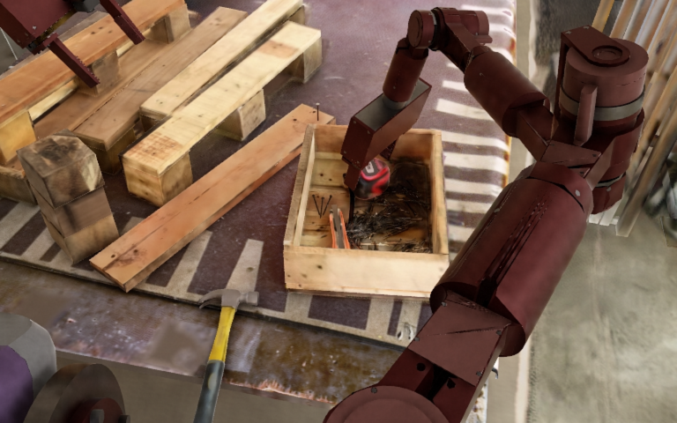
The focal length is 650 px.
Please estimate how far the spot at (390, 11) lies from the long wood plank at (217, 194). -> Approx. 820 mm.
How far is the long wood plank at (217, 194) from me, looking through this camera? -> Approx. 1166 mm.
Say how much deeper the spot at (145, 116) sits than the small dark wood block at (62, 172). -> Approx. 286 mm.
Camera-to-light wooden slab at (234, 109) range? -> Approx. 1253 mm.
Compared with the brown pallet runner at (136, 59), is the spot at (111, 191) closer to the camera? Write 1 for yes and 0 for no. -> 1
